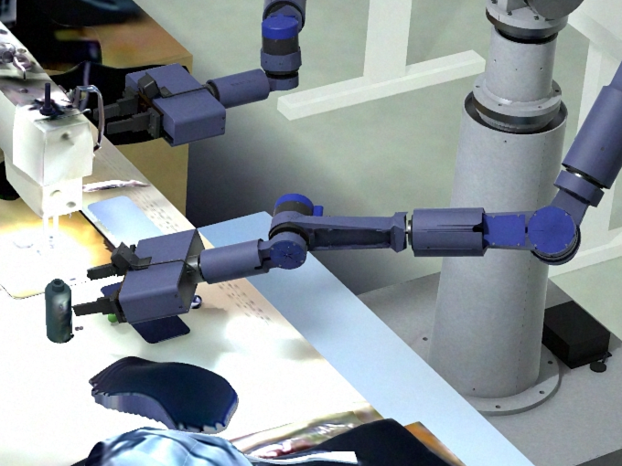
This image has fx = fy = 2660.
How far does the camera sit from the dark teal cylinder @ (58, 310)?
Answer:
Roughly 3.58 m.
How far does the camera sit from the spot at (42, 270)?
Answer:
Roughly 3.75 m.
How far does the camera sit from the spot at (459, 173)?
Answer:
Roughly 4.11 m.
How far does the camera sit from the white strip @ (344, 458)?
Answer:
Roughly 3.39 m.
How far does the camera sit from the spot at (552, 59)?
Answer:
Roughly 4.00 m.
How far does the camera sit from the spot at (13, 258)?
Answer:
Roughly 3.77 m.
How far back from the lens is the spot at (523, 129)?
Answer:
4.03 m, roughly.
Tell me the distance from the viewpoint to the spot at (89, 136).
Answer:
Depth: 3.65 m.
